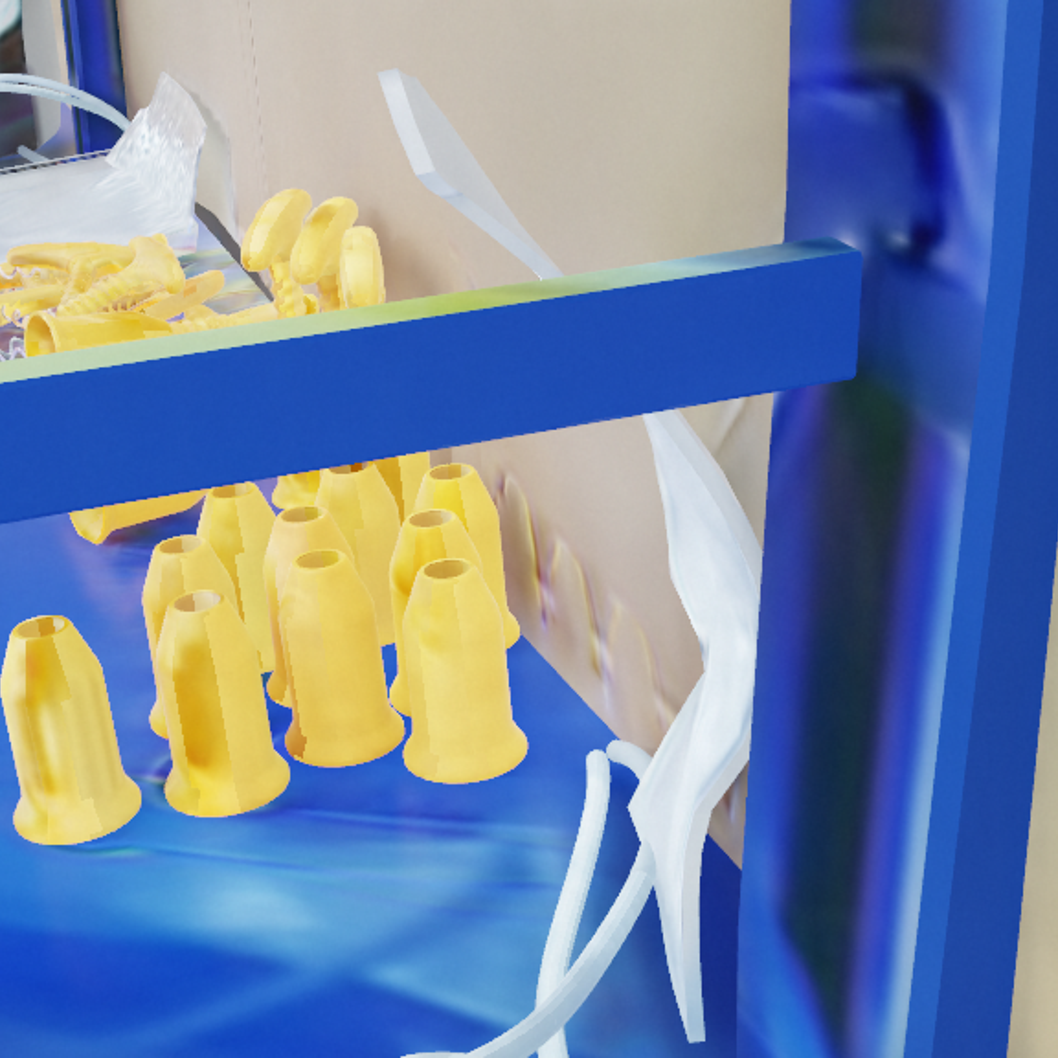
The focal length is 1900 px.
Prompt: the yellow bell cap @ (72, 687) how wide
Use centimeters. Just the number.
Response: 2.7

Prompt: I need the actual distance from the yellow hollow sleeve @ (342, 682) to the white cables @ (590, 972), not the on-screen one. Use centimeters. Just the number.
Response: 15.3

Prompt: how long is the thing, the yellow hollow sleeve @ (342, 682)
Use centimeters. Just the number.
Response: 5.9

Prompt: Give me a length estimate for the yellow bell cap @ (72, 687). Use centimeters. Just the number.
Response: 5.9

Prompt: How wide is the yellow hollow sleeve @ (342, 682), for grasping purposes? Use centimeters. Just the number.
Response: 2.6

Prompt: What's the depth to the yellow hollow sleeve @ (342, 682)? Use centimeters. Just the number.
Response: 51.1

